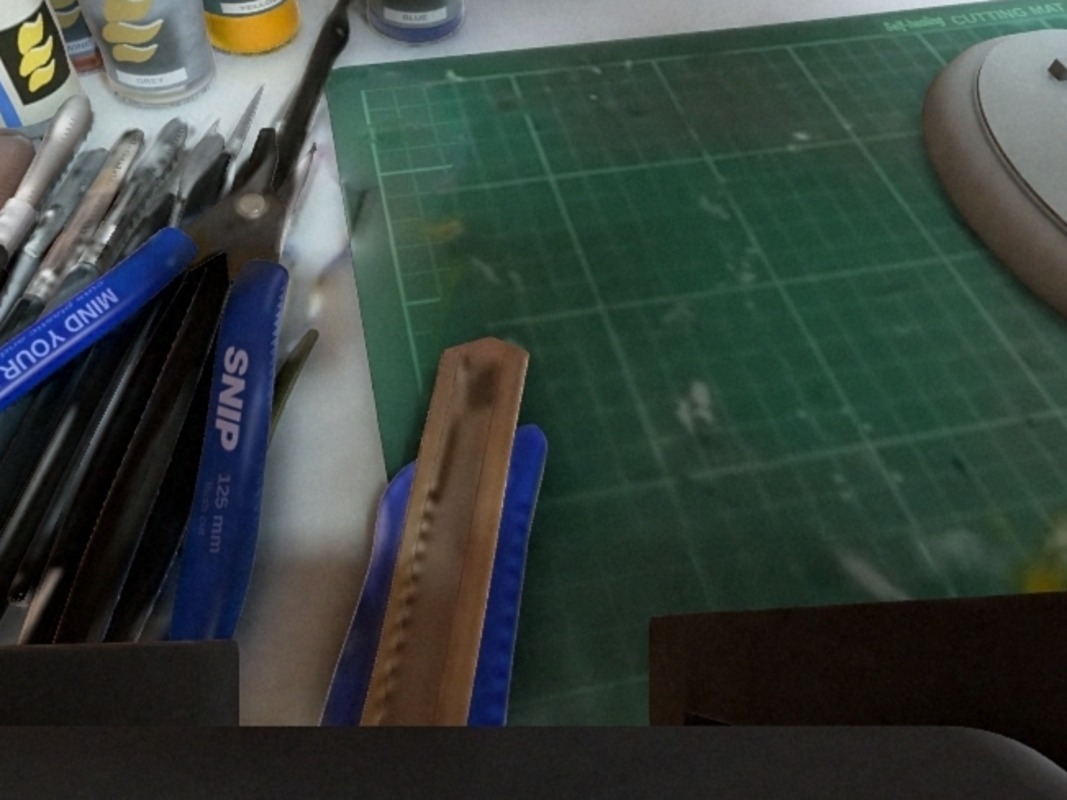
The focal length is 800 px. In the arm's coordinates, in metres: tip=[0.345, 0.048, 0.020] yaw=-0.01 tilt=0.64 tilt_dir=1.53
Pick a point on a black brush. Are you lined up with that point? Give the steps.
Black brush: pixel (90, 610)
Where the gripper would land if it went straight down: (440, 737)
Gap right in the image ≈ -0.065 m
Gap up in the image ≈ 0.023 m
Image right, in the arm's axes = (cos(yaw), sin(yaw)) = (cos(-0.01), sin(-0.01)) = (1.000, -0.010)
Image up, in the arm's axes = (-sin(yaw), cos(yaw)) = (0.010, 1.000)
Move = gap right × image right + gap up × image up = -0.065 × (1.000, -0.010) + 0.023 × (0.010, 1.000) = (-0.065, 0.024) m
New position = tip + move = (0.345, 0.048) + (-0.065, 0.024) = (0.280, 0.072) m
Length of the move = √((-0.065)² + 0.024²) = 0.069 m
Lined up (within 0.02 m)? 0.069 ≥ 0.02, so no
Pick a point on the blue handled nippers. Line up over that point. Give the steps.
Blue handled nippers: pixel (131, 282)
Where the gripper would land if it went straight down: (440, 737)
Gap right in the image ≈ -0.074 m
Gap up in the image ≈ 0.099 m
Image right, in the arm's axes = (cos(yaw), sin(yaw)) = (cos(-0.01), sin(-0.01)) = (1.000, -0.010)
Image up, in the arm's axes = (-sin(yaw), cos(yaw)) = (0.010, 1.000)
Move = gap right × image right + gap up × image up = -0.074 × (1.000, -0.010) + 0.099 × (0.010, 1.000) = (-0.073, 0.100) m
New position = tip + move = (0.345, 0.048) + (-0.073, 0.100) = (0.272, 0.148) m
Length of the move = √((-0.073)² + 0.100²) = 0.124 m
Lined up before the move (within 0.02 m)? 0.124 ≥ 0.02, so no
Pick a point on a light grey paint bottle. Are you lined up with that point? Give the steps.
Light grey paint bottle: pixel (138, 5)
Where the gripper would land if it went straight down: (440, 737)
Gap right in the image ≈ -0.086 m
Gap up in the image ≈ 0.185 m
Image right, in the arm's axes = (cos(yaw), sin(yaw)) = (cos(-0.01), sin(-0.01)) = (1.000, -0.010)
Image up, in the arm's axes = (-sin(yaw), cos(yaw)) = (0.010, 1.000)
Move = gap right × image right + gap up × image up = -0.086 × (1.000, -0.010) + 0.185 × (0.010, 1.000) = (-0.084, 0.186) m
New position = tip + move = (0.345, 0.048) + (-0.084, 0.186) = (0.261, 0.234) m
Length of the move = √((-0.084)² + 0.186²) = 0.204 m
Lined up (within 0.02 m)? 0.204 ≥ 0.02, so no
